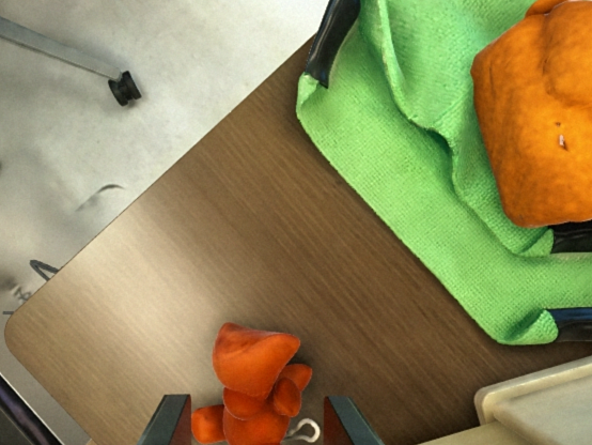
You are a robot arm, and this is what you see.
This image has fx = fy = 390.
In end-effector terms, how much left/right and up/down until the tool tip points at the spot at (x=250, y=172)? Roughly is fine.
0 centimeters left, 9 centimeters up

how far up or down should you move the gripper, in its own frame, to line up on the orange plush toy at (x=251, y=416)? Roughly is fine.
3 centimeters down

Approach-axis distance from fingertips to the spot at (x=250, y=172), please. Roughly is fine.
11 centimeters

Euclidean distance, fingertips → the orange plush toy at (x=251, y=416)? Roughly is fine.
8 centimeters

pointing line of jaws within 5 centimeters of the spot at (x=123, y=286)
No

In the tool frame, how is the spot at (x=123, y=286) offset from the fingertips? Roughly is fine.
7 centimeters left, 3 centimeters up, 11 centimeters forward

